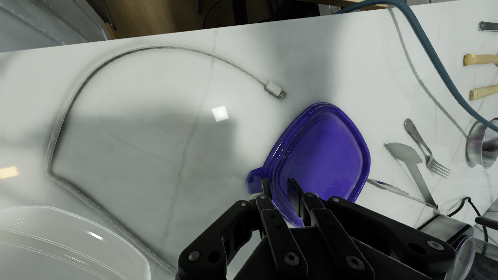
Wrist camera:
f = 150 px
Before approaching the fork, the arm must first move 278mm to the right and 60mm up.
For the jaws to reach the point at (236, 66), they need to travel 42mm to the left, 129mm up and 15mm forward.
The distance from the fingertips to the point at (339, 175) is 125mm.
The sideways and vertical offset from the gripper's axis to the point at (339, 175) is 110mm to the right and 11mm down.
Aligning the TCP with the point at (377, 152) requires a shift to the right.
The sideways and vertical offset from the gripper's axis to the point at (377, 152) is 201mm to the right and 16mm up.
